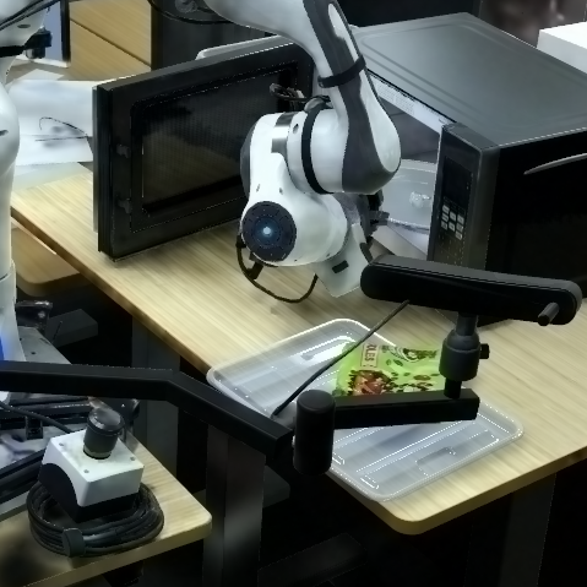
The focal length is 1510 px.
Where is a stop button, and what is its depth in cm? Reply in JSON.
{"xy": [113, 479], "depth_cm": 152.8}
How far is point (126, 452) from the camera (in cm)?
156.2
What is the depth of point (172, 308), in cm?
192.5
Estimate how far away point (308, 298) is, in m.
1.964
